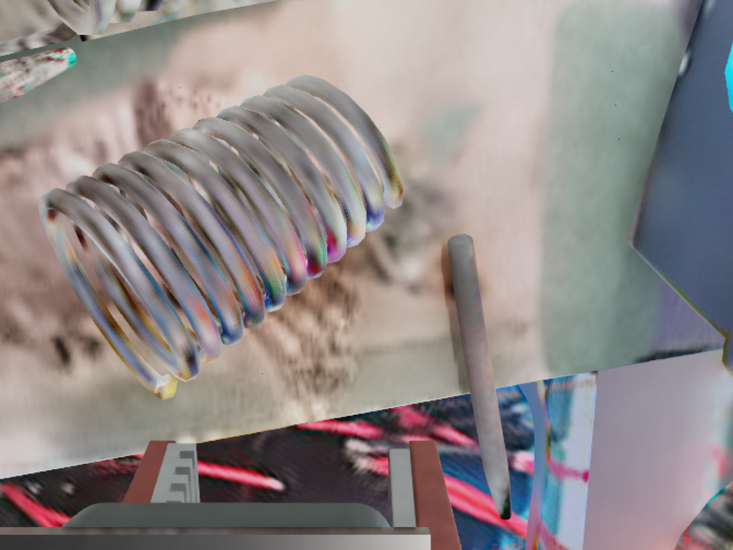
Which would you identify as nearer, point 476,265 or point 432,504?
point 432,504

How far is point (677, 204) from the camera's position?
0.833 feet

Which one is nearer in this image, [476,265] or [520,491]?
[476,265]

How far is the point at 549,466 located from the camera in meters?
0.527

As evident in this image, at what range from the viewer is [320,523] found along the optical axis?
0.235ft

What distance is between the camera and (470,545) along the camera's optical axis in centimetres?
53.2

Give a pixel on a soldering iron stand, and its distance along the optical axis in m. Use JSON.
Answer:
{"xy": [228, 205], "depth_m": 0.179}

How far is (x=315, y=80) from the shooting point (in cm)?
19.8

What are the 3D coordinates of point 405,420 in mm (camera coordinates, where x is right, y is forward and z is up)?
(18, 491, -66)

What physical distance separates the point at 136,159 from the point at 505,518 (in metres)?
0.163

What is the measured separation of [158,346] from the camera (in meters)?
0.200

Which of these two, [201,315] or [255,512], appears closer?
[255,512]

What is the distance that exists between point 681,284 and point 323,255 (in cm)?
9.6

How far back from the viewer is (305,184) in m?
0.187

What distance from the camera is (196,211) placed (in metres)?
0.176

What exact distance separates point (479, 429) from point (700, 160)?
90mm

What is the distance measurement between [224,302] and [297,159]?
28mm

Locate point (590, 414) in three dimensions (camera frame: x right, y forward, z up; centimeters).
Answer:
(10.6, 51.0, -6.6)
